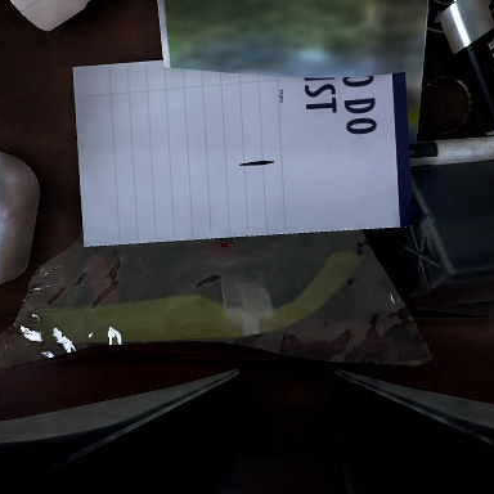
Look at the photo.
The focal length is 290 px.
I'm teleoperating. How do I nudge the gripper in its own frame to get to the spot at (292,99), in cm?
right by 0.2, up by 7.8, forward by 6.2
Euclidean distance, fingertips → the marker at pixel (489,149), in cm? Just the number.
11.4
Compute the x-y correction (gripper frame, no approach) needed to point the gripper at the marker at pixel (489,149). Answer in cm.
right by 7.9, up by 6.1
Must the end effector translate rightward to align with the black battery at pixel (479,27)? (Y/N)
Y
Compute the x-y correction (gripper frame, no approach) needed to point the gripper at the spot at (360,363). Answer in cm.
right by 2.8, down by 1.2
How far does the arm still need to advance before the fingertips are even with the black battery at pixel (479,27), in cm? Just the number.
6.0
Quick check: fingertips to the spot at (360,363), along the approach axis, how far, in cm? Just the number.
1.9
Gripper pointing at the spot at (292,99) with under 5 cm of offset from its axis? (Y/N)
N
